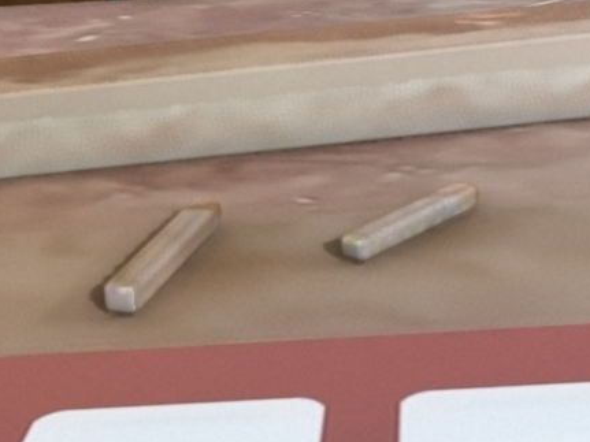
The range from the camera to the long brown wooden plank near (216, 100) is 17.1 in.
Measured from the camera, the short square stick near (163, 263) is 13.5 in away.
Relative to the camera, the short rounded stick near (451, 200) sits at a depth of 14.8 in.
The estimated depth of the surface at (233, 71) from the camera is 17.0 in.
From the viewpoint of this photo, the surface at (137, 186) is 16.5 in away.
In the real scene, the long brown wooden plank near (216, 100) and the short rounded stick near (451, 200) are separated by 3.5 in, point to point.
The distance separating the surface at (137, 186) and the surface at (233, 71) is roughly 1.8 in.
The extra depth of the surface at (127, 136) over the surface at (568, 403) is 7.9 in.
